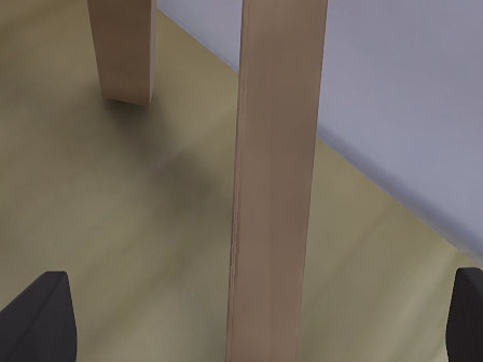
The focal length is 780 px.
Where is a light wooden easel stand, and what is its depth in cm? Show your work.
Position in the image: (285, 176)
Opposite edges: (237, 101), (318, 105)
Size in the image = sqrt((318 - 237)^2 + (105 - 101)^2) = 81 px
Real size: about 1.8 cm
Depth = focal length * real size / size in the image = 780 * 1.8 / 81 = 17.3 cm
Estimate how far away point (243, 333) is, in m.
0.196
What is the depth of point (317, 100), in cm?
17.5
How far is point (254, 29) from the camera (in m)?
0.169
